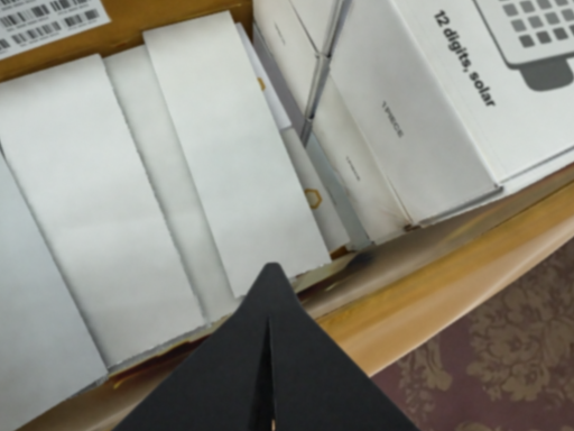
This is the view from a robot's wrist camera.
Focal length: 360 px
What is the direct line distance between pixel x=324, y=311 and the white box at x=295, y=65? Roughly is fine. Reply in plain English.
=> The Euclidean distance from pixel x=324, y=311 to the white box at x=295, y=65 measures 21 centimeters.
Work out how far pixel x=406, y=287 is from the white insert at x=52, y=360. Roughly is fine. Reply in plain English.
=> The real-world distance between pixel x=406, y=287 and the white insert at x=52, y=360 is approximately 24 centimeters.
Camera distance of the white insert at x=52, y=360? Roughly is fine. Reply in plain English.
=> The white insert at x=52, y=360 has a depth from the camera of 25 centimeters.
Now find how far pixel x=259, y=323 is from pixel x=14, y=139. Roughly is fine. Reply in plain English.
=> The estimated distance from pixel x=259, y=323 to pixel x=14, y=139 is 32 centimeters.
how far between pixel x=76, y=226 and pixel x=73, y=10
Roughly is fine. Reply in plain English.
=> The 3D distance between pixel x=76, y=226 and pixel x=73, y=10 comes to 17 centimeters.
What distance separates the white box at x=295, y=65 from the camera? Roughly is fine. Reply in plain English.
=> The camera is separated from the white box at x=295, y=65 by 31 centimeters.
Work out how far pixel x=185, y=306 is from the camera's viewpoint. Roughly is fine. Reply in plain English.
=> The distance from the camera to pixel x=185, y=306 comes out to 27 centimeters.
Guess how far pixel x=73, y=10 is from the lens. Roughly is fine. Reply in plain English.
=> Relative to the camera, pixel x=73, y=10 sits at a depth of 29 centimeters.
